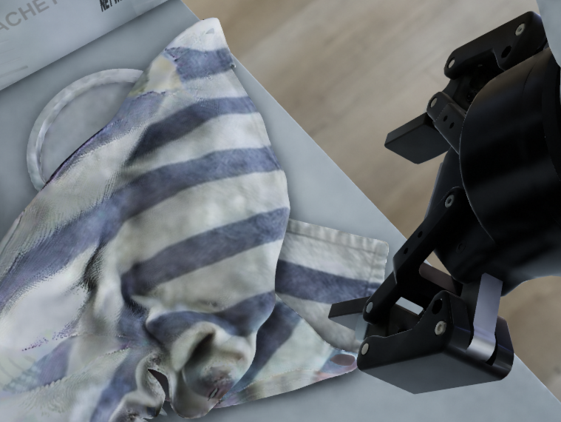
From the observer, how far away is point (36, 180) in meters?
0.53

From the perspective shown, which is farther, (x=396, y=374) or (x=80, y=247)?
(x=80, y=247)

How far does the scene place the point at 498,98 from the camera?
24.6 centimetres

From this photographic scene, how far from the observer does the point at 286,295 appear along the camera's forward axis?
1.597 feet

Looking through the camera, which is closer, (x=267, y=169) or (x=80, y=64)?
(x=267, y=169)

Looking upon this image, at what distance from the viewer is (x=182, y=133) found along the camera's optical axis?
51.1 cm

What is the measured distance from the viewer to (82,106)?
1.844 ft

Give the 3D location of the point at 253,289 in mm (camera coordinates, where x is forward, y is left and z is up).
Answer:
(465, 16, -47)

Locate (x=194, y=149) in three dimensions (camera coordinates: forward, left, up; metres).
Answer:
(0.500, 0.056, 0.039)

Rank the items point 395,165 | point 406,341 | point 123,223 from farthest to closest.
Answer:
1. point 395,165
2. point 123,223
3. point 406,341

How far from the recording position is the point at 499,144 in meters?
0.24

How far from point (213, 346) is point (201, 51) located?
0.22 m

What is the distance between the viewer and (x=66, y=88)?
22.12 inches

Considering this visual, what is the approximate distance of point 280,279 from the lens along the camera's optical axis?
490 mm

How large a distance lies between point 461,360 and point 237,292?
22.4 centimetres

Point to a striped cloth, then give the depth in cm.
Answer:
(64, 323), 44.9 cm

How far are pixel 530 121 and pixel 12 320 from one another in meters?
0.35

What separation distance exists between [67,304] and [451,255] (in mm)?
261
